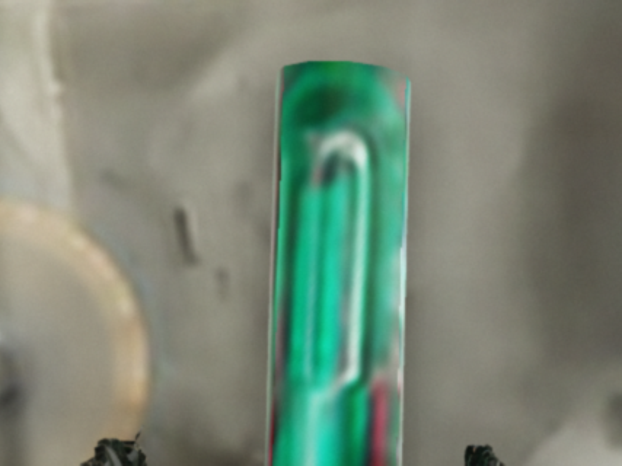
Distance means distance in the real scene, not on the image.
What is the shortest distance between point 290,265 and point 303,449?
30 millimetres

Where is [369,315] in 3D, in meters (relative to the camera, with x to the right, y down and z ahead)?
(0.010, 0.013, 0.099)

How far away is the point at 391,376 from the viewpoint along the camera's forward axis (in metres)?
0.102

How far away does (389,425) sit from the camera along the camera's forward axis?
10.2 cm

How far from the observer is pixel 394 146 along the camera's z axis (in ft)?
0.335

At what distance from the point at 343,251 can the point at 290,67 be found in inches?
1.29

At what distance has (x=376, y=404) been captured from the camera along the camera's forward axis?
10.0 centimetres

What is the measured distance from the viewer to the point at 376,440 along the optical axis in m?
0.100

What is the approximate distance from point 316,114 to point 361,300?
3.1cm

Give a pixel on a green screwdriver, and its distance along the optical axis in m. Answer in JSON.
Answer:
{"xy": [357, 222], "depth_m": 0.099}

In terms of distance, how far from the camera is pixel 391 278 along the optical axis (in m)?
0.102

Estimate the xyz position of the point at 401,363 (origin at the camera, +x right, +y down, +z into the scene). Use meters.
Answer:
(0.016, 0.023, 0.106)

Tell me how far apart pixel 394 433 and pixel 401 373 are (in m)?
0.010

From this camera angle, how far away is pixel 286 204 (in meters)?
0.103

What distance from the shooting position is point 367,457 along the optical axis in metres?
0.099
